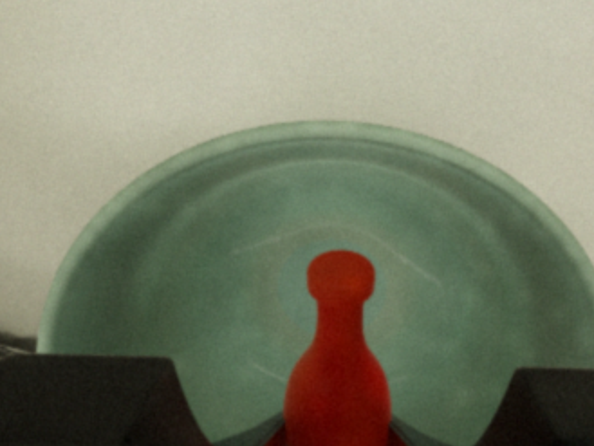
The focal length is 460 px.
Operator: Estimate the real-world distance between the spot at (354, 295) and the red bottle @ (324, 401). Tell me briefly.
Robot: Measured point to point, the spot at (354, 295) and the red bottle @ (324, 401) are 0.032 m apart.
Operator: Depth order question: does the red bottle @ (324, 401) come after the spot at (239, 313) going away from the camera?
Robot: No.
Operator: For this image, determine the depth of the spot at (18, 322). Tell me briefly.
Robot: Along the camera's viewing axis, the spot at (18, 322) is 0.240 m out.
